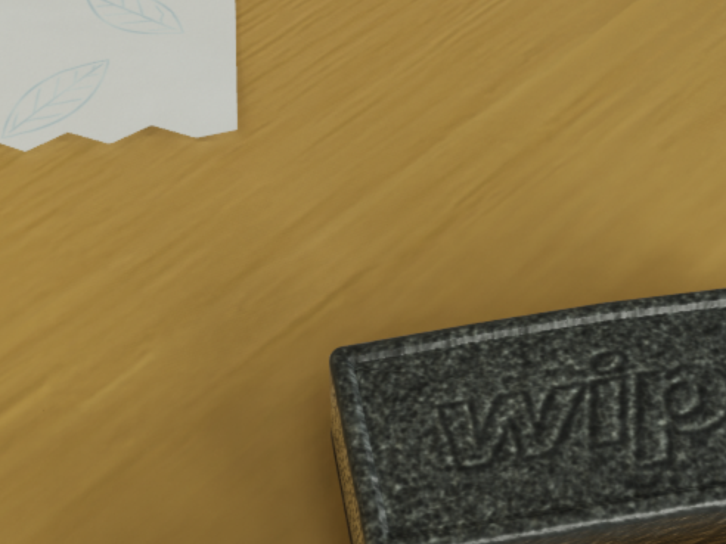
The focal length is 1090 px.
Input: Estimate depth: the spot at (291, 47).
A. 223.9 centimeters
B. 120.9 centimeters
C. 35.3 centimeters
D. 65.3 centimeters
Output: C. 35.3 centimeters
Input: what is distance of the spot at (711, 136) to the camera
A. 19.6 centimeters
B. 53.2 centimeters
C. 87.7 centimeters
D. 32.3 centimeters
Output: D. 32.3 centimeters
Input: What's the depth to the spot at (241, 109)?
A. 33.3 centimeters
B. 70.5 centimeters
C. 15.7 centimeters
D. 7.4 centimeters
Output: A. 33.3 centimeters
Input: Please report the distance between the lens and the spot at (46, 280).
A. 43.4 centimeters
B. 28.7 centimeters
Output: B. 28.7 centimeters
